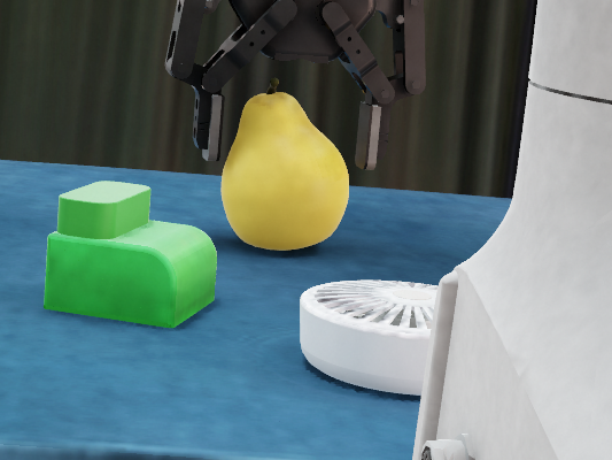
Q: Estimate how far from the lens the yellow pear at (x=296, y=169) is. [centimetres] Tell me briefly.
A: Roughly 85.1 cm.
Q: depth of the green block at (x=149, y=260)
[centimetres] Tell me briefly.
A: I'd say 68.2 cm.
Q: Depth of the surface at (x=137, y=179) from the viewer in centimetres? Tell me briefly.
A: Maybe 107.2 cm.
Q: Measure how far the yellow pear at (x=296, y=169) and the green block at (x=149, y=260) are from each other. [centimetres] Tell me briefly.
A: They're about 18.6 cm apart.
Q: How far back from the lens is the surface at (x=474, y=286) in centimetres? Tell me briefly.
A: I'd estimate 42.1 cm.
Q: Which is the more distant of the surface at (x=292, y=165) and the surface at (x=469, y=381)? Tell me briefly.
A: The surface at (x=292, y=165), by depth.
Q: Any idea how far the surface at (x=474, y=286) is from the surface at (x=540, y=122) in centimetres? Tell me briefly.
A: About 4.8 cm apart.
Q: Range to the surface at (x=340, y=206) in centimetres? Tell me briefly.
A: Depth: 86.9 cm.
